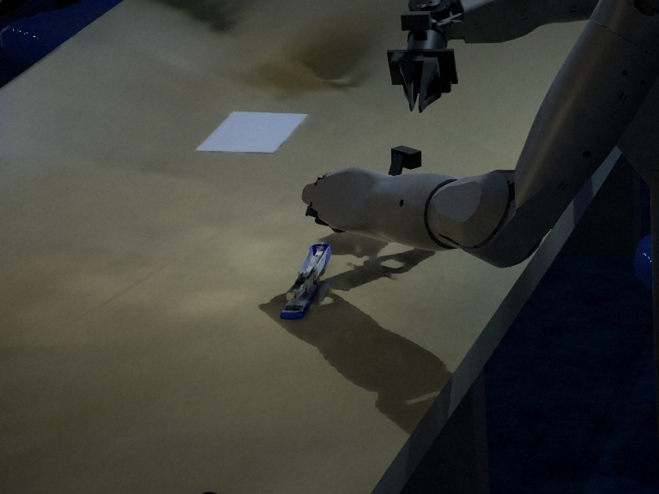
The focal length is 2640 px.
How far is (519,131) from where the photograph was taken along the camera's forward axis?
450.9 cm

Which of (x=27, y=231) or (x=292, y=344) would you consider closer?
(x=292, y=344)

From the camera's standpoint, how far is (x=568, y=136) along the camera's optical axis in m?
3.349

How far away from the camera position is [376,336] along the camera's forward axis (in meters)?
3.682

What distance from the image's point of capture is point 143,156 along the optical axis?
4.516m

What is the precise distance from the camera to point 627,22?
332.5 centimetres

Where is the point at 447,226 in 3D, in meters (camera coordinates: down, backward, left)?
(-0.026, -3.468, -0.155)

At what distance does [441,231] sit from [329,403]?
0.271 m

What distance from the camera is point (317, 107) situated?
15.472 ft

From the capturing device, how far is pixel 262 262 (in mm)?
3989

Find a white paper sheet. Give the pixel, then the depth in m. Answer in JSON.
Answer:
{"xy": [250, 128], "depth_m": 4.619}

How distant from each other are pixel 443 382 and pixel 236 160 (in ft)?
3.429

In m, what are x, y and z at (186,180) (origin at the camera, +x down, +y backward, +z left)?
(-0.110, -4.380, 0.237)

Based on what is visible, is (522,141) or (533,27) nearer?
(533,27)

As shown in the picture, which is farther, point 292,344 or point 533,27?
point 533,27

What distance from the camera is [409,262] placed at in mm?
3947

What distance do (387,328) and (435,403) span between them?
0.874 feet

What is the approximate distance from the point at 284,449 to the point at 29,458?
1.072 ft
